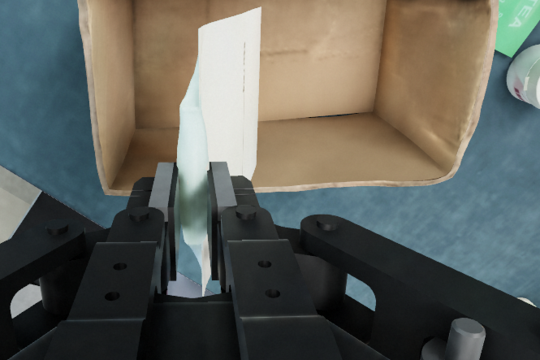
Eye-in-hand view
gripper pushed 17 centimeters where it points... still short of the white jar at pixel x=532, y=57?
Yes.
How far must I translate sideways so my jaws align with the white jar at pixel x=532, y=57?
29.4 centimeters to the right.
